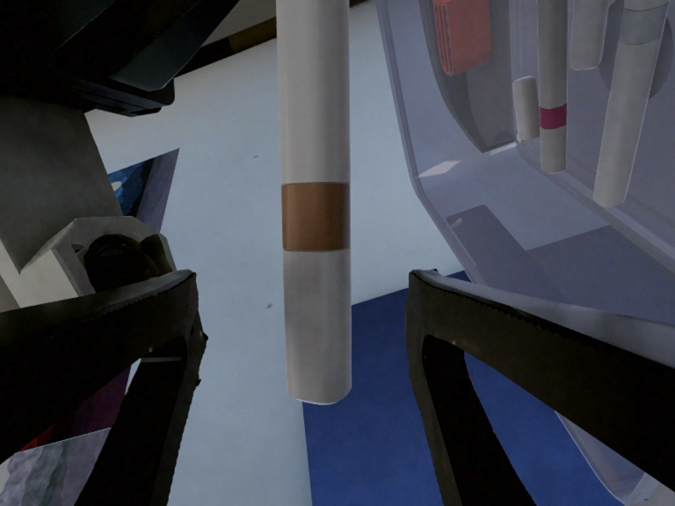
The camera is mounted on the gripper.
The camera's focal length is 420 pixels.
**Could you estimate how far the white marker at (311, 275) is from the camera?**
About 7.7 cm

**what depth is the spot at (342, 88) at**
About 7.5 cm

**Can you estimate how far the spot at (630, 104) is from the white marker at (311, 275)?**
About 18.7 cm

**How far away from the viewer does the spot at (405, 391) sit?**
About 30.3 cm

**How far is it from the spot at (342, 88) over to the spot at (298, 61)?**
About 0.9 cm

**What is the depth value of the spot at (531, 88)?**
About 27.4 cm

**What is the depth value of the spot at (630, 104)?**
About 19.3 cm

